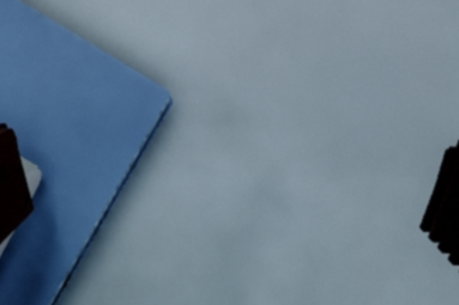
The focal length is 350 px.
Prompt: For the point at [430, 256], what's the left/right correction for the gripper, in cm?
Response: 8.1 to the right

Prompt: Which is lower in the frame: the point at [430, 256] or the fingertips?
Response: the point at [430, 256]

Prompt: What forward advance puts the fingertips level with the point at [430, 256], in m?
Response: 0.040

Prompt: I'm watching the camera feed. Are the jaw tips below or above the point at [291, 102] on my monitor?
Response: below

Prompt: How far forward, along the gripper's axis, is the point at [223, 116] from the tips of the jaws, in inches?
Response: 2.3

